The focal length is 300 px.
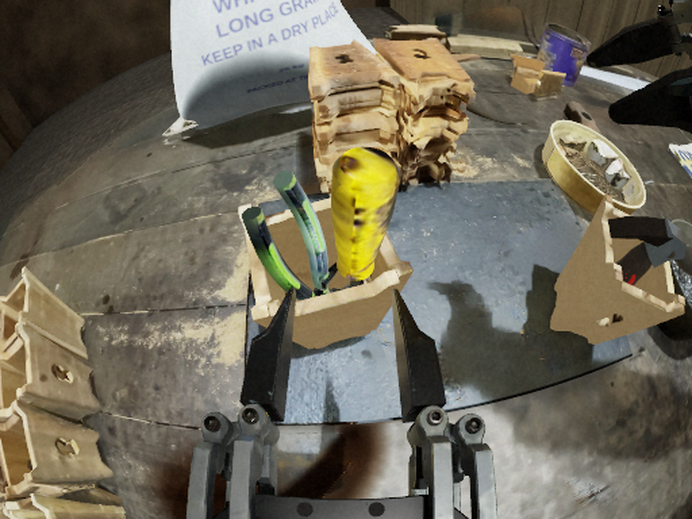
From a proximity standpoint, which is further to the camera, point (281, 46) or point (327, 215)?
point (281, 46)

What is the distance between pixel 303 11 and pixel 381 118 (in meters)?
0.25

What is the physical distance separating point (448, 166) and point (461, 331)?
0.25 m

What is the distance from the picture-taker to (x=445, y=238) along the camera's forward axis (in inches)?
16.23

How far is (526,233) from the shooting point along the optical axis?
405 mm

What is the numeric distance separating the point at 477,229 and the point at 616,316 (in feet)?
0.78

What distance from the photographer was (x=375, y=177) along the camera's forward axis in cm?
14.3

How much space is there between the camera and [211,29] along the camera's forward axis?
31.9cm

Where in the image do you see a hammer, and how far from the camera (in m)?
[672,241], 0.161 m

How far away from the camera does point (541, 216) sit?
419 mm

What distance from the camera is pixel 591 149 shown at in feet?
1.57

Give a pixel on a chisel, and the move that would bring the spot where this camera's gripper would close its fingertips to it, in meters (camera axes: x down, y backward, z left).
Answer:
[372, 206], offset (-0.041, -0.010, -0.014)

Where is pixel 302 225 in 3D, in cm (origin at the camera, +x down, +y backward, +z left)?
(-2.8, -24.5, 3.6)

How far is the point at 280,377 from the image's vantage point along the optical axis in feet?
0.33

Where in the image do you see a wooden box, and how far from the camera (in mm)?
(75,462), 213 mm

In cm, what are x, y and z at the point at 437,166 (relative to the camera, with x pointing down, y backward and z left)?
(-14.5, -44.1, -14.2)

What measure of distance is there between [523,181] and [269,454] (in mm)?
548

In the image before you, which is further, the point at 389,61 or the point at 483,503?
the point at 389,61

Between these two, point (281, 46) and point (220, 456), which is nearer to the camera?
point (220, 456)

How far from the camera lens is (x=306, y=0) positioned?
0.38 meters
